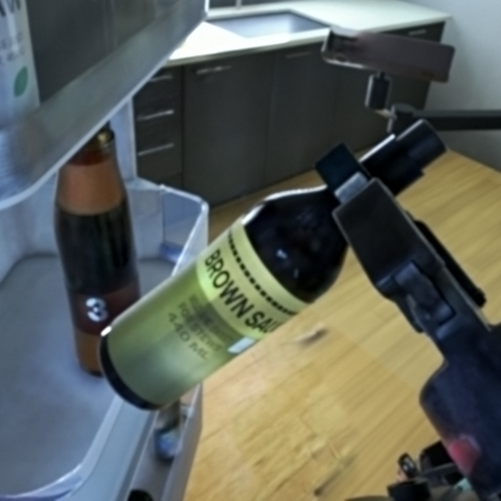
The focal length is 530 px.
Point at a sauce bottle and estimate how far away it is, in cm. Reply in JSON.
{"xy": [146, 356], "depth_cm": 29.4}
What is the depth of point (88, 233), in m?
0.393
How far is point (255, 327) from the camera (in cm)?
28.9
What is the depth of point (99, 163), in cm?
37.7
